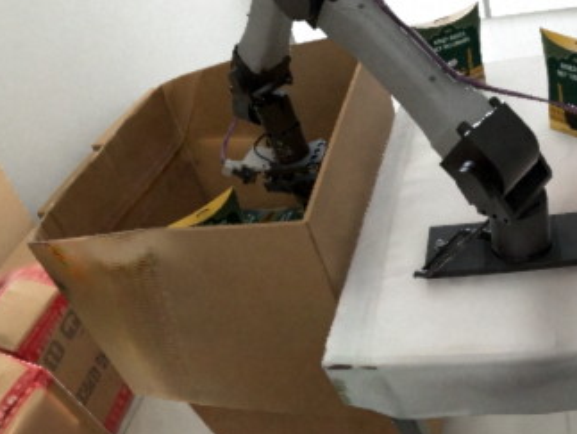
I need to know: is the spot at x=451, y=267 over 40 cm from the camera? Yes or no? Yes.
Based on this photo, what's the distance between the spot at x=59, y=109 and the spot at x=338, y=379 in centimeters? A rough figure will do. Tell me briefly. Just about 174 cm.
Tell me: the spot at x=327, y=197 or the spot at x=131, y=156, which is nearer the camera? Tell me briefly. Going with the spot at x=327, y=197.
